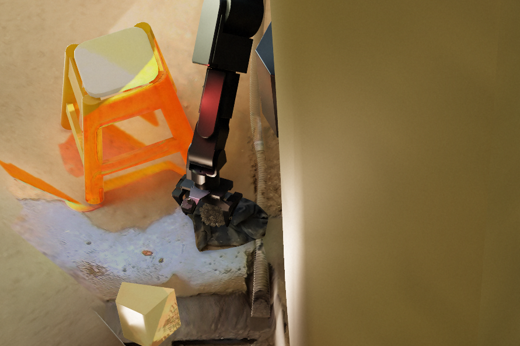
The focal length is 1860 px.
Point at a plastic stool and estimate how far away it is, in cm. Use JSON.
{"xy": [135, 51], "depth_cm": 415.2}
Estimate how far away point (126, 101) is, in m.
4.104
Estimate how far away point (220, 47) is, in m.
3.990
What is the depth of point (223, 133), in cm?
404.5
